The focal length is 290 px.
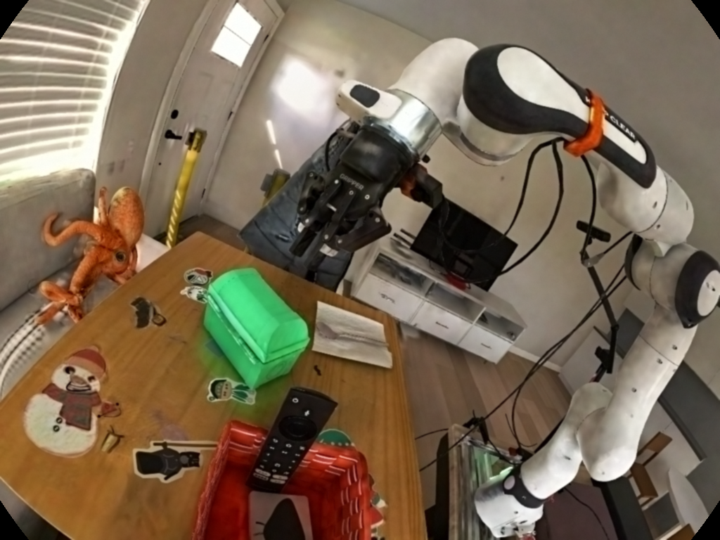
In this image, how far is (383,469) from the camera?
0.321 meters

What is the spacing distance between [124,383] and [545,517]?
879 mm

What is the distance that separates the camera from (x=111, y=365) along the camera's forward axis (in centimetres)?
24.9

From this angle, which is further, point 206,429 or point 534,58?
point 206,429

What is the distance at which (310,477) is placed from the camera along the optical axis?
25.0 centimetres

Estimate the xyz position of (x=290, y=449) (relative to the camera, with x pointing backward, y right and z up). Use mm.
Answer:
(-208, -57, -148)

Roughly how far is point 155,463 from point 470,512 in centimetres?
67.1

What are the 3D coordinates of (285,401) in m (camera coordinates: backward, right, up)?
(-0.193, -0.053, -0.094)

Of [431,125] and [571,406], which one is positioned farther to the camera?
[571,406]

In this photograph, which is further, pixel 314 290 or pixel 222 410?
pixel 314 290

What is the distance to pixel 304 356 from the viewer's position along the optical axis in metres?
0.446

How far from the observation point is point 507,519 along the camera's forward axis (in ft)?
1.410

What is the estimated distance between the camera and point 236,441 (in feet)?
0.723

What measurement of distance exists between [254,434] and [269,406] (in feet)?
0.395

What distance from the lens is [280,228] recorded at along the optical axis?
0.837 metres

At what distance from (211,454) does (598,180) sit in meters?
0.583

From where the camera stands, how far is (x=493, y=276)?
324 millimetres

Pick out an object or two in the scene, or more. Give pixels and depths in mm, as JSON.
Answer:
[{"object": "green box", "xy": [245, 313], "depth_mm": 332}, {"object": "barrier post", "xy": [200, 136], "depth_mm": 1317}, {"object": "silver spoon", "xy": [330, 335], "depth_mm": 517}, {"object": "white kitchen paper", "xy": [356, 346], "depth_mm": 523}, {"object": "black remote control", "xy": [272, 467], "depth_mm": 214}]
